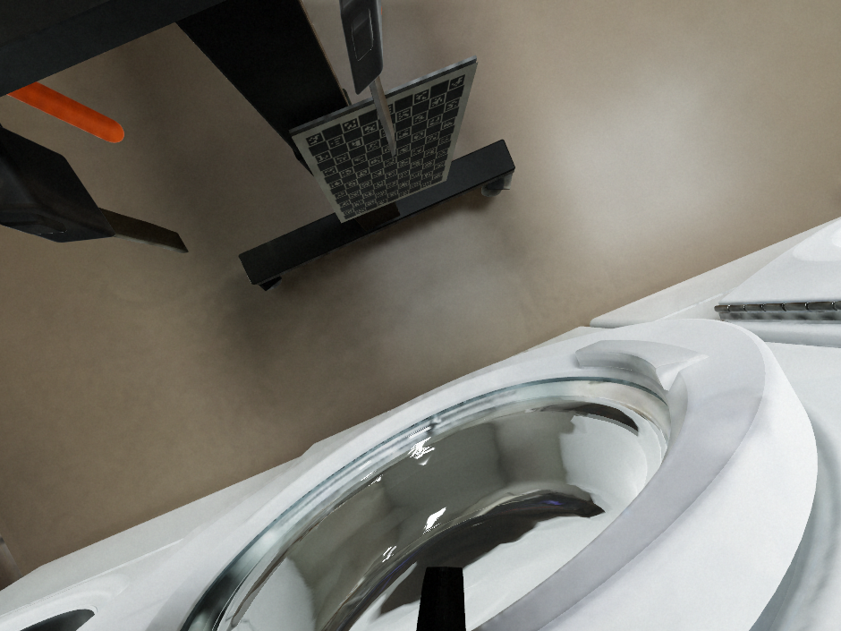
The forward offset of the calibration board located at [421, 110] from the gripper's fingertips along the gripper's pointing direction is 29.5 centimeters.
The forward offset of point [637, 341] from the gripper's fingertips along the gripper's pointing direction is 22.3 centimeters.
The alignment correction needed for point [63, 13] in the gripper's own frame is 13.7 centimeters to the left and 20.0 centimeters up.
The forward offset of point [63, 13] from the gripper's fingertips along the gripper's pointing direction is 2.2 centimeters.
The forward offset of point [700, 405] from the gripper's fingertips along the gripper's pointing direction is 7.0 centimeters.
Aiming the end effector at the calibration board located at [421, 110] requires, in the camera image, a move up.
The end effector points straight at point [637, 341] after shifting 17.1 centimeters to the right and 7.5 centimeters up.
